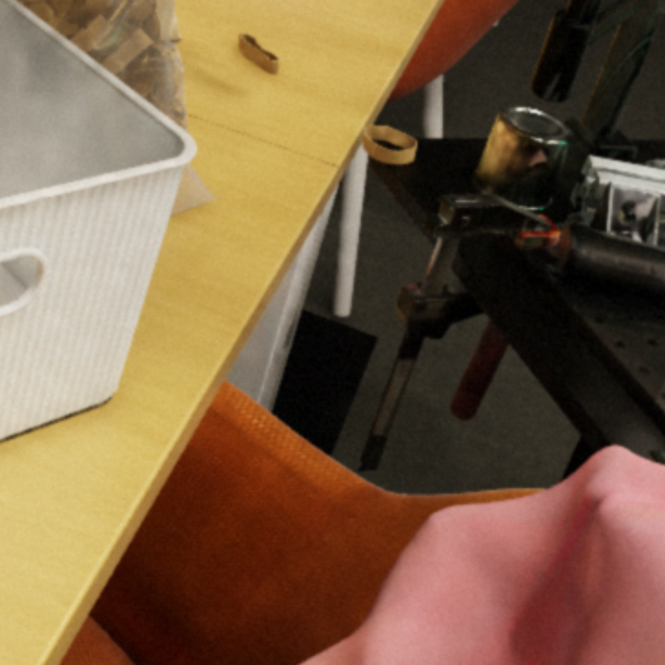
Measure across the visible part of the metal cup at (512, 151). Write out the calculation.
Physical size ~ 5.9 cm
Endpoints: (486, 142), (560, 169)
Size in pixels = sqrt((560 - 486)**2 + (169 - 142)**2) = 79 px
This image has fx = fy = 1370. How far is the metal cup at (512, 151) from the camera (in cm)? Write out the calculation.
Depth = focal length * physical size / size in pixels = 1370 * 5.9 / 79 = 102.3 cm
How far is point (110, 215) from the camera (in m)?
0.65
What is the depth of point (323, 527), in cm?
85.6
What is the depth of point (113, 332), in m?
0.71
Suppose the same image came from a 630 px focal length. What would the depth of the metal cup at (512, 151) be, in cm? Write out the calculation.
Depth = focal length * physical size / size in pixels = 630 * 5.9 / 79 = 47.1 cm
